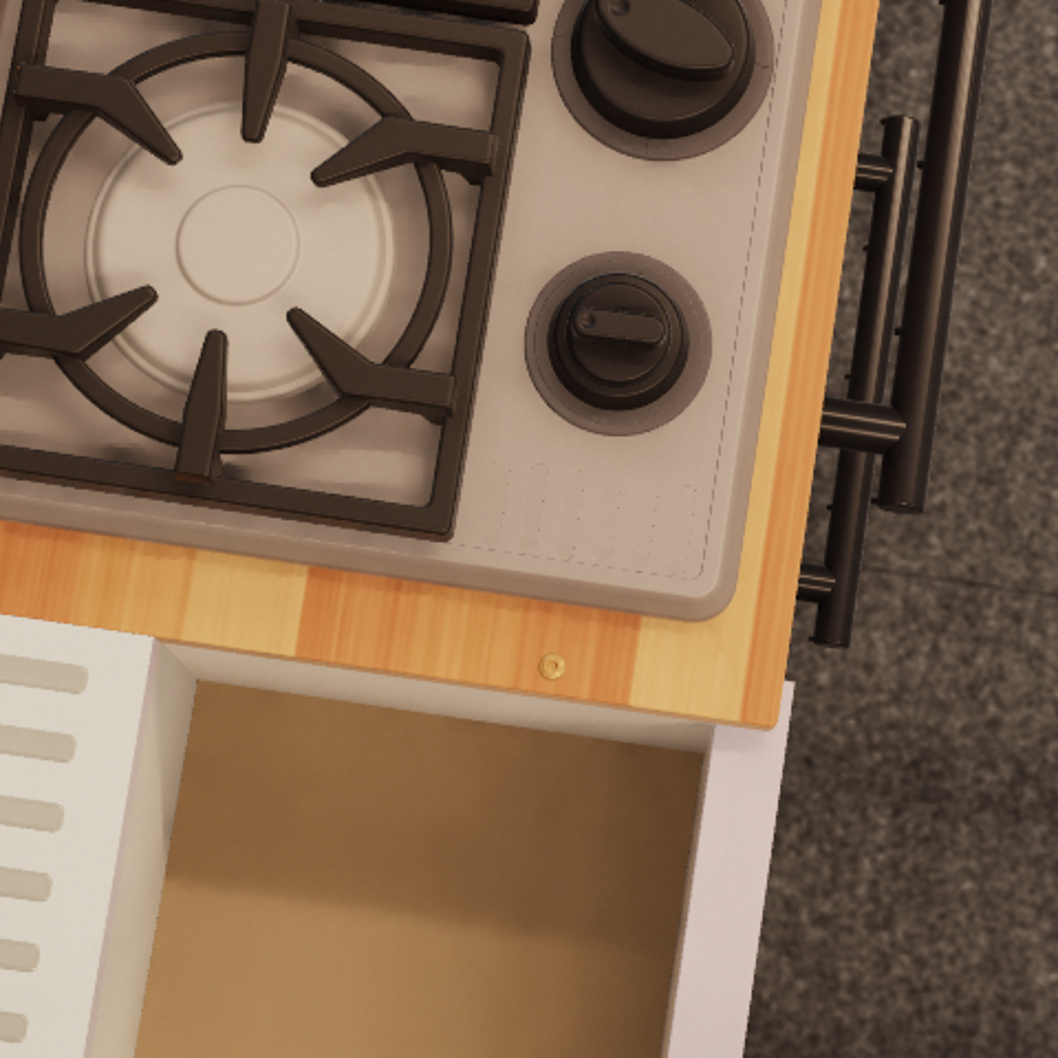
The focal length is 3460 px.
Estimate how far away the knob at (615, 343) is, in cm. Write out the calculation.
Physical size ≈ 3.6 cm
Edges: (568, 391), (667, 292)
Apparent size = √((667 − 568)² + (391 − 292)²) = 140 px
Depth = focal length × physical size ÷ apparent size = 3460 × 3.6 ÷ 140 = 89.0 cm
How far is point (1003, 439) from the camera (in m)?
1.437
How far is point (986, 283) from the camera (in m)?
1.447
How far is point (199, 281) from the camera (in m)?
0.886
